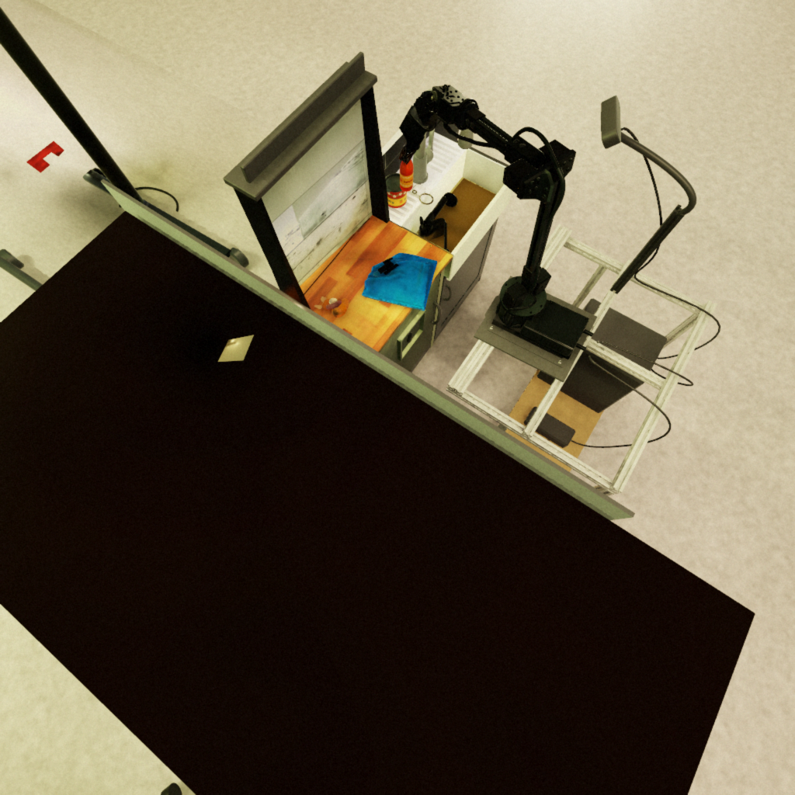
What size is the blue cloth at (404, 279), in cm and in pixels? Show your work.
True span: about 15.5 cm
Edges: (371, 271), (430, 286)
Span in pixels = sqrt((430 - 371)^2 + (286 - 271)^2) = 61 px
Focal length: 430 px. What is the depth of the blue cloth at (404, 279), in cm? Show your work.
Distance = focal length * true span / span in pixels = 430 * 15.5 / 61 = 109.3 cm
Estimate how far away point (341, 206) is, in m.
1.00
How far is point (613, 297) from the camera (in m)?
1.03
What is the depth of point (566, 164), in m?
0.67
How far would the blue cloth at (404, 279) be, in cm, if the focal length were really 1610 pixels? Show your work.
Distance = focal length * true span / span in pixels = 1610 * 15.5 / 61 = 409.1 cm
